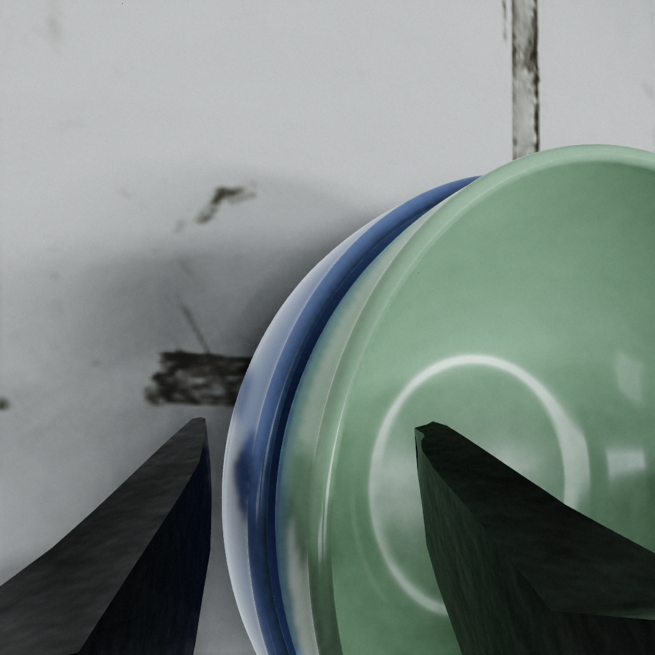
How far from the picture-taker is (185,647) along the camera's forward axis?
10.3 cm

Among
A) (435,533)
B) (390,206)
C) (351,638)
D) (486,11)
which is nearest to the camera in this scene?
(435,533)

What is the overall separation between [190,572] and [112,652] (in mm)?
28

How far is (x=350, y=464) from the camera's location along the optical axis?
15.4cm

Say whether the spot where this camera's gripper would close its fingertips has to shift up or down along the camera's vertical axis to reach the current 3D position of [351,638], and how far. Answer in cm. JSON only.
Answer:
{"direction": "down", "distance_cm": 4.0}

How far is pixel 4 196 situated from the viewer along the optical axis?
15.2 centimetres

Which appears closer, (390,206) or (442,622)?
(442,622)

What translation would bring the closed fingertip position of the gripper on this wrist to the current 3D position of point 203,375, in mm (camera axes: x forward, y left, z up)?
(43, 28, 11)

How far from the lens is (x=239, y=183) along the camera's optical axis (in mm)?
179

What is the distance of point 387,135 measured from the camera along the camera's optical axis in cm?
20.2

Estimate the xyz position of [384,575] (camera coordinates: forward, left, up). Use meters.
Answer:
(0.155, -0.013, -0.055)

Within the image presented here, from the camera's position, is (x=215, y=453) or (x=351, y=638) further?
(x=215, y=453)

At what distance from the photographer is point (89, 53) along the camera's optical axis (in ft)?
0.534

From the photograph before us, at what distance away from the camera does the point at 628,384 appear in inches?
7.14

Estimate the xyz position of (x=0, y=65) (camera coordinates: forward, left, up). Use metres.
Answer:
(0.153, 0.072, 0.058)

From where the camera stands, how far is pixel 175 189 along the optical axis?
171mm

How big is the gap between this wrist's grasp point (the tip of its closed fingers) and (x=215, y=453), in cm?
5.1

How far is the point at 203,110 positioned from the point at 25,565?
0.373 ft

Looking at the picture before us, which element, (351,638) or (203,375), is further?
(203,375)

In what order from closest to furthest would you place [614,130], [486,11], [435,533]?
[435,533] → [486,11] → [614,130]

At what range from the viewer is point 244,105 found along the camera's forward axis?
0.181m

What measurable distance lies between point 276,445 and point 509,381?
61 mm

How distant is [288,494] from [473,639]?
0.109ft

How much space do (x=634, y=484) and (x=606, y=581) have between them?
11.9cm

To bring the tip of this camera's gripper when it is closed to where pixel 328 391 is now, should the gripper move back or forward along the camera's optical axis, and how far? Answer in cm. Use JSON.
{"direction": "back", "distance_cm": 2.7}

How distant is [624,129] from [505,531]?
211 mm

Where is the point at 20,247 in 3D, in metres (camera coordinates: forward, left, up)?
(0.153, 0.067, 0.018)
